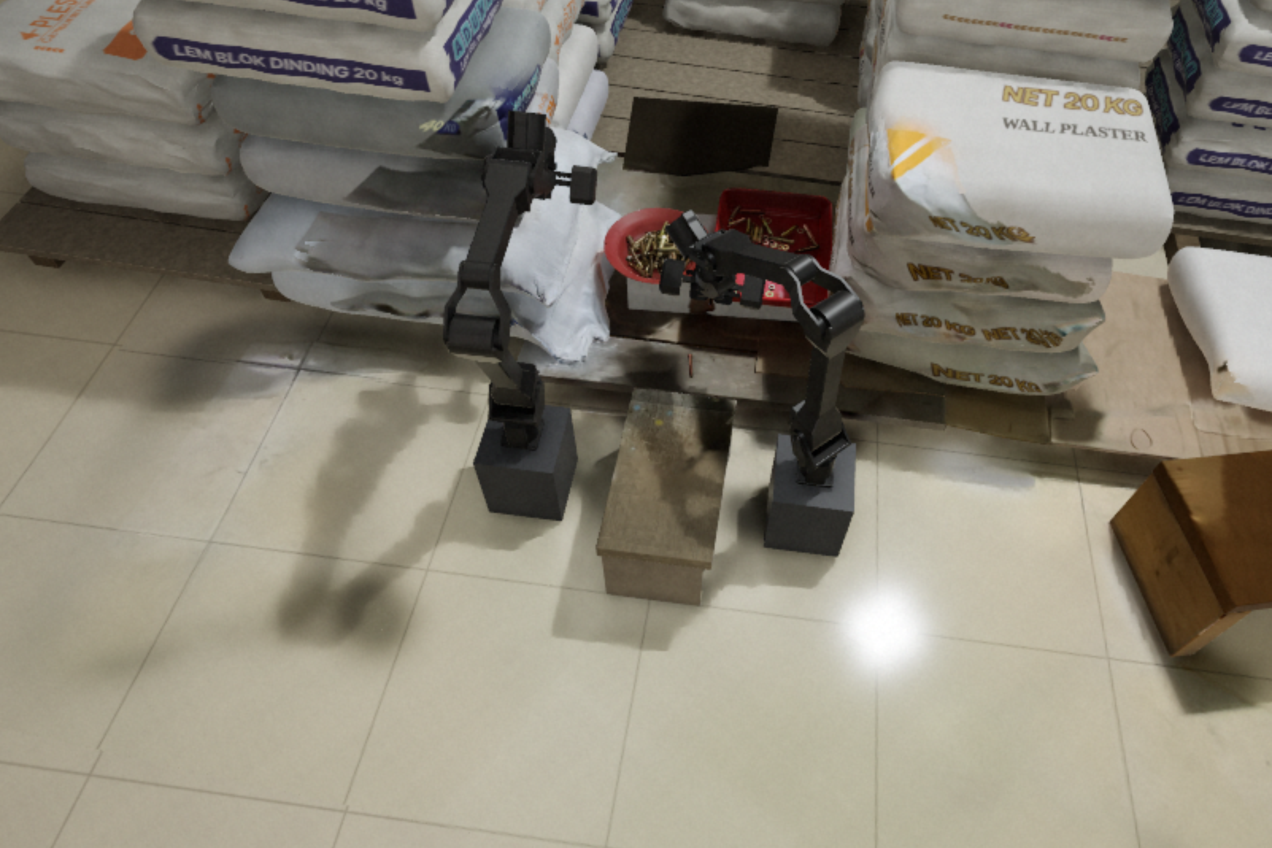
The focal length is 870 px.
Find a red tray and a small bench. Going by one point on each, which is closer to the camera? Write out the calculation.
Red tray: at (774, 204), depth ≈ 189.2 cm
Small bench: at (674, 477), depth ≈ 148.7 cm
Comparison: 148.7 < 189.2
Closer to the camera: small bench
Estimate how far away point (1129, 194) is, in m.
1.373
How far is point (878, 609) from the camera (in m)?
1.562
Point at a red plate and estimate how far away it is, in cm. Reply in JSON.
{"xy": [618, 240], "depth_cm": 180.1}
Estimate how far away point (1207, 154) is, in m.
1.955
